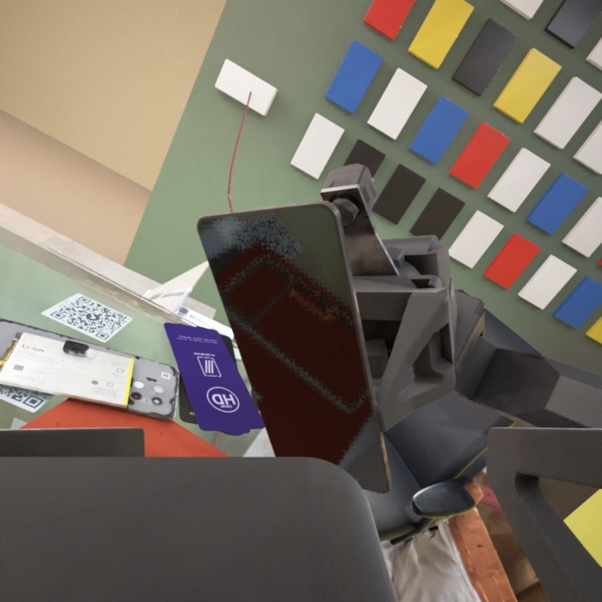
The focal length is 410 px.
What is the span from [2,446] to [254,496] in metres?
0.05

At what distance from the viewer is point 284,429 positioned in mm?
239

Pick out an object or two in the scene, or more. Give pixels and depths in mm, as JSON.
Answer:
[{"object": "purple screen guard card", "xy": [193, 345], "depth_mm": 467}, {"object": "black screen guard card", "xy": [183, 400], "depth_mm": 390}, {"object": "white battery", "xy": [73, 378], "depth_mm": 338}]

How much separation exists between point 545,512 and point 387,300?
0.17m

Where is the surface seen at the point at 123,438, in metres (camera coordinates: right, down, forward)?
(-0.042, 0.033, 0.098)

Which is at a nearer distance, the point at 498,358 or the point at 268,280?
the point at 268,280

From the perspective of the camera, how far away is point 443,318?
0.766ft

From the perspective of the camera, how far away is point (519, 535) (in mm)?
95

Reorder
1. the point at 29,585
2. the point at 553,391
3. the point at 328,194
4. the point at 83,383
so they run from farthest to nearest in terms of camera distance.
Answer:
1. the point at 553,391
2. the point at 83,383
3. the point at 328,194
4. the point at 29,585

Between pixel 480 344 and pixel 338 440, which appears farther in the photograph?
pixel 480 344

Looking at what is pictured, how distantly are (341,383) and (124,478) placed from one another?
172mm

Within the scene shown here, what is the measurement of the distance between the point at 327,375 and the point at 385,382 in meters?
0.03

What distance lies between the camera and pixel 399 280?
26.7 cm

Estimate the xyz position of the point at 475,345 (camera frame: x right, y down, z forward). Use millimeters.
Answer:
(248, 64, 589)

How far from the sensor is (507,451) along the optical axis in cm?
10.1

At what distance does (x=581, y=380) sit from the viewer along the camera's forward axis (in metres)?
0.47

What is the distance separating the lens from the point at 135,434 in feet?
0.35

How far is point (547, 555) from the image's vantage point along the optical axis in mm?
86
